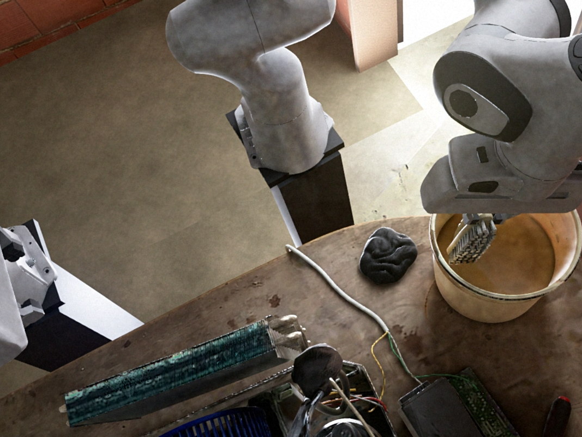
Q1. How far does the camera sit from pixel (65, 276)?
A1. About 120cm.

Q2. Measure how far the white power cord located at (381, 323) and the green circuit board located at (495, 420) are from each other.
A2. About 23cm.

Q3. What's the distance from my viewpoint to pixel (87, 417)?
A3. About 71cm.

